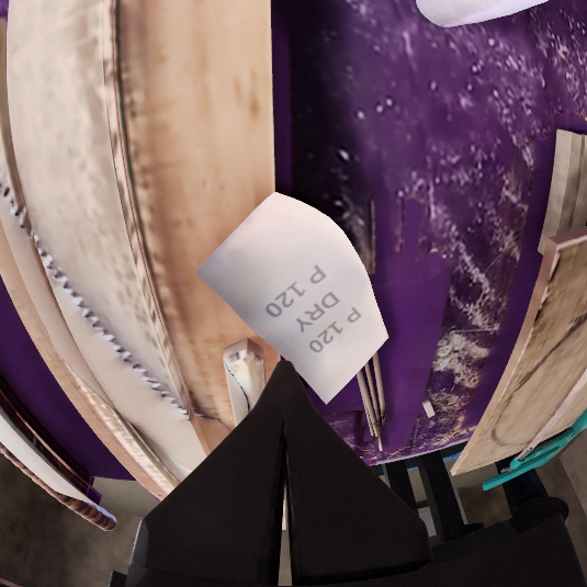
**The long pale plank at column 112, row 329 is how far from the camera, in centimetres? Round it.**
13

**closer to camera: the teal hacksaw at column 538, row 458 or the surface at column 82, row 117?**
surface at column 82, row 117

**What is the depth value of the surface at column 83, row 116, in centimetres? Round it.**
8

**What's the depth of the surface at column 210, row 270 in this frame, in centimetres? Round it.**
12

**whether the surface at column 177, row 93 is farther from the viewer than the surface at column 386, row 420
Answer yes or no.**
No.

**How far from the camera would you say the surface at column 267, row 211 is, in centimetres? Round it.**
11

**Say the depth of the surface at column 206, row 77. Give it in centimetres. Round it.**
9

